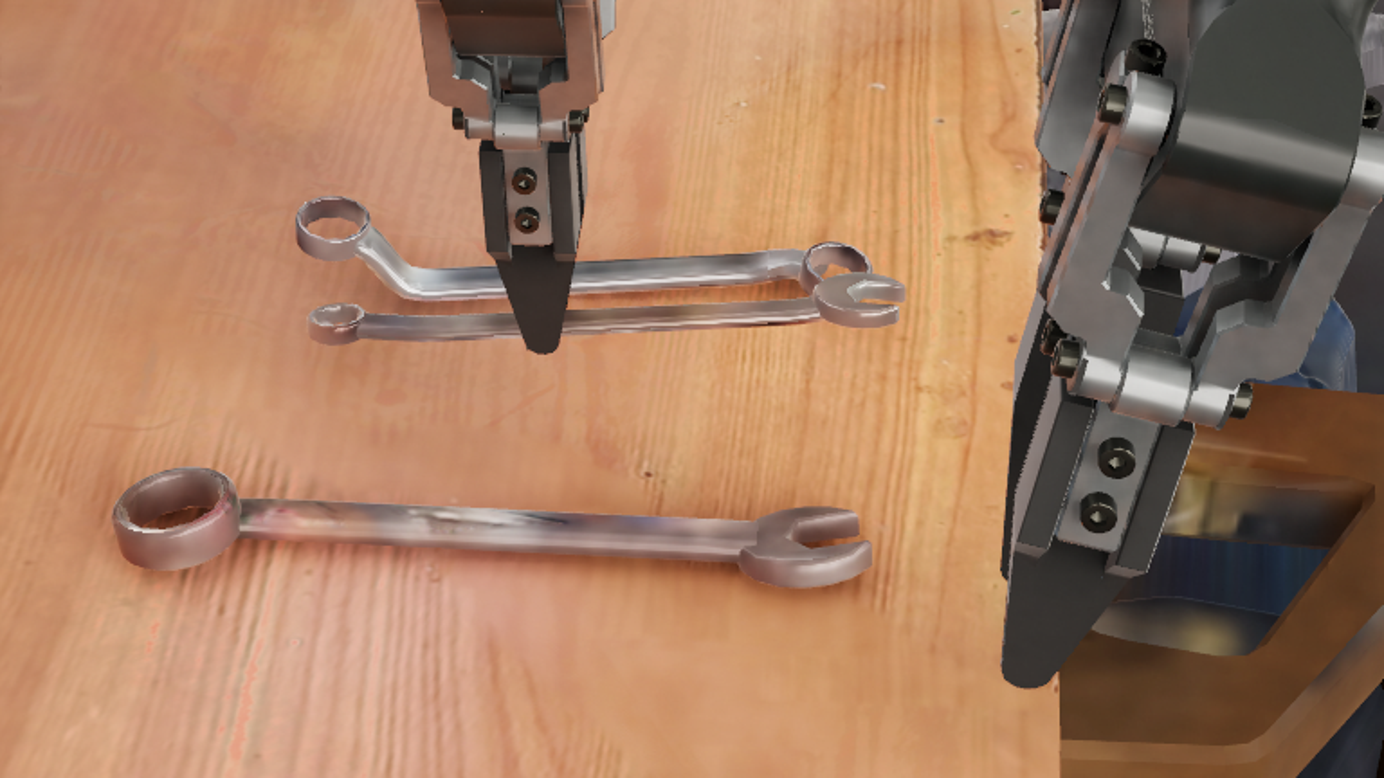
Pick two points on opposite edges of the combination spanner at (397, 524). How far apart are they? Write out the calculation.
Physical span ≈ 16.6 cm
Edges: (111, 516), (848, 537)
Span in the image = √((848 - 111)² + (537 - 516)²) = 737 px
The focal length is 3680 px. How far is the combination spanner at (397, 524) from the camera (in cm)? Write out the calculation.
Distance from the camera = focal length × physical span / span in the image = 3680 × 16.6 / 737 = 82.9 cm
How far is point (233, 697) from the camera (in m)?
0.78
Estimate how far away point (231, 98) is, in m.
1.00
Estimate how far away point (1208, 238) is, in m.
0.51
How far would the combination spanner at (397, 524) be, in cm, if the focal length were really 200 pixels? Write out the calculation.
Distance from the camera = focal length × physical span / span in the image = 200 × 16.6 / 737 = 4.5 cm
